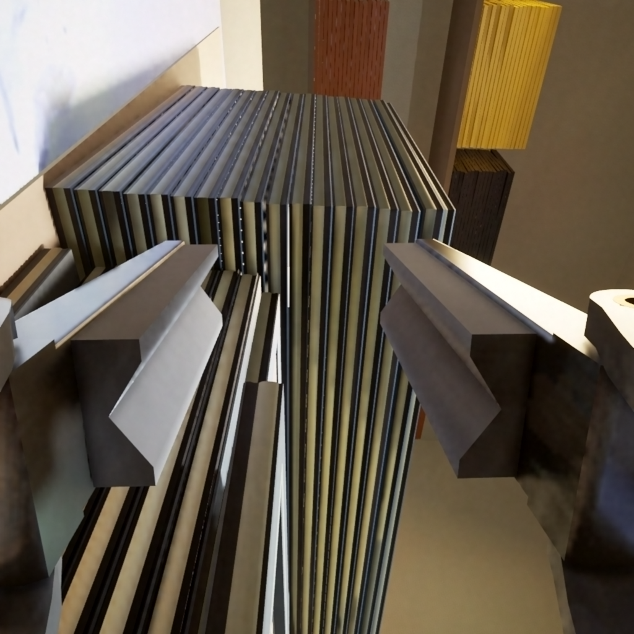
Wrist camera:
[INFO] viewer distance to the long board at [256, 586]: 9.9 centimeters.
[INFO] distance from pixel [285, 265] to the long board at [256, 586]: 20.4 centimeters.
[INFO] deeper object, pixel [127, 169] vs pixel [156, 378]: Pixel [127, 169].
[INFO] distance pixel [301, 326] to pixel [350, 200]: 8.2 centimeters.
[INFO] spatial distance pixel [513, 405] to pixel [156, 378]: 4.9 centimeters.
